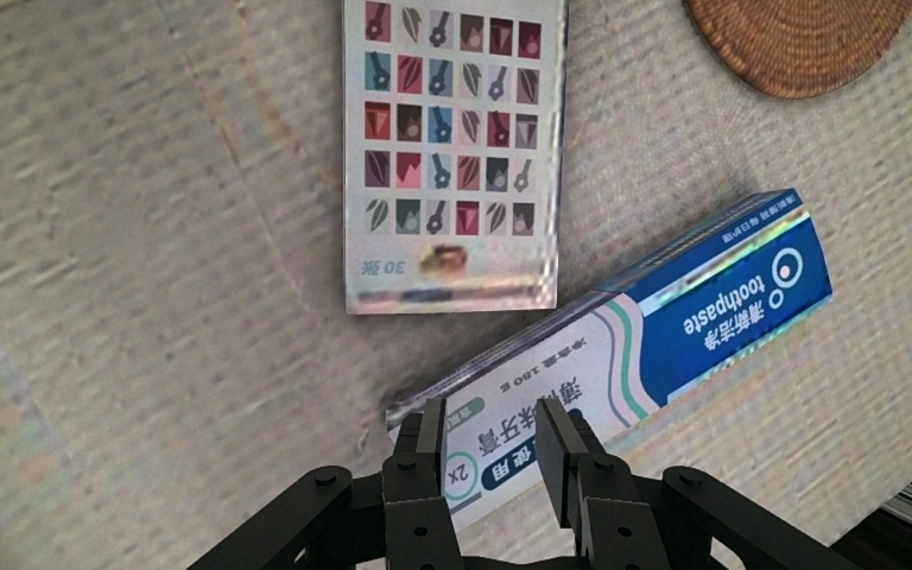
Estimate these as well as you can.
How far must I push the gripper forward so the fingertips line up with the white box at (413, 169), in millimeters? About 66 mm along the axis.
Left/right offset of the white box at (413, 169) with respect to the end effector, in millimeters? 30 mm left.
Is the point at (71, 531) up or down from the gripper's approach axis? Move the gripper down.
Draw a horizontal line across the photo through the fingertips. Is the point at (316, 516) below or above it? In the photo, the point at (316, 516) is below the fingertips.
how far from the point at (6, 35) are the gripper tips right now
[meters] Close to 0.235 m.
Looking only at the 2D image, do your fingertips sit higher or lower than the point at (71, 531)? The fingertips are higher in the 2D image.
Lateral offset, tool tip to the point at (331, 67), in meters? My estimate is 0.066 m left.
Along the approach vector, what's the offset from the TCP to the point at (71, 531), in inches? 1.6 in.
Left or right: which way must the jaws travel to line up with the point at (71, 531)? Left!
